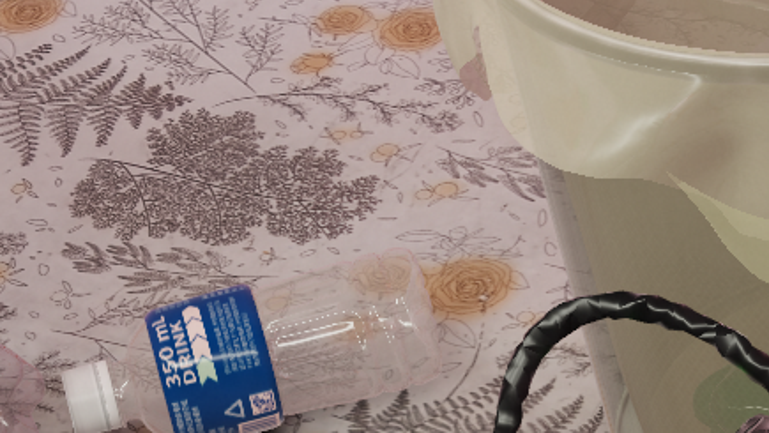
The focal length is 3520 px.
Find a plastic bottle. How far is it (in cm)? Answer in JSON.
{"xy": [331, 327], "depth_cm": 152.5}
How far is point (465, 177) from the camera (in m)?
1.70
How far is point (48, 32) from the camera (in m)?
1.84
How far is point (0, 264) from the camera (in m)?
1.68
